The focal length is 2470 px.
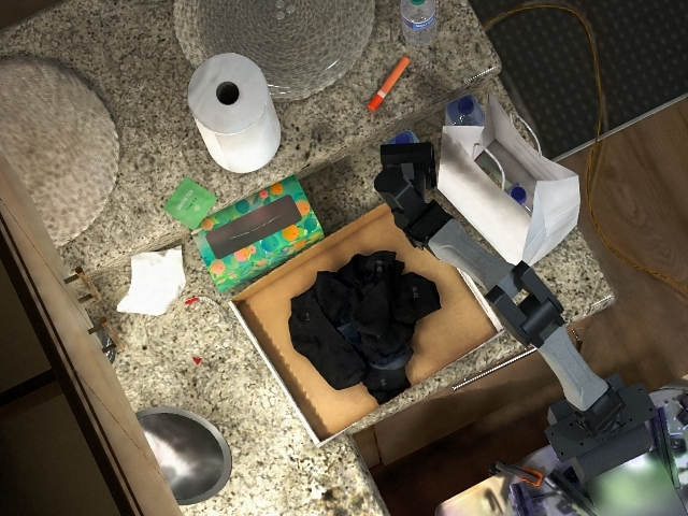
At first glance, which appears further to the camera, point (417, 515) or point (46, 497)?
point (417, 515)

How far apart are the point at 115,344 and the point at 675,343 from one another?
1.854m

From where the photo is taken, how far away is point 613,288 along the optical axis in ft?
17.974

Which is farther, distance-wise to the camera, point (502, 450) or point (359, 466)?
point (502, 450)

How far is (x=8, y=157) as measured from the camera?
15.097ft

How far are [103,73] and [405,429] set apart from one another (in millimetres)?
976

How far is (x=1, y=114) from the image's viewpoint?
4.621m

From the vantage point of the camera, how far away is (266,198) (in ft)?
15.043

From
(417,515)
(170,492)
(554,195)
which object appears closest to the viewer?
(170,492)

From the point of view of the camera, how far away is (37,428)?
3.057 meters

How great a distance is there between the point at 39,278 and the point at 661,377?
8.062 feet

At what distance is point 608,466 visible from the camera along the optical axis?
4.510 metres

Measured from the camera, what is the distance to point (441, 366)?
4584 millimetres

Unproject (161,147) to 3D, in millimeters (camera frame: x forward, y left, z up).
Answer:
(4594, 339, 205)

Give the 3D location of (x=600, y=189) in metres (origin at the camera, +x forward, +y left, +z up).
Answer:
(5.533, -0.575, 0.153)

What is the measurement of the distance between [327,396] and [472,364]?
0.905 feet

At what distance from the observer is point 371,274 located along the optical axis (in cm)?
458.2
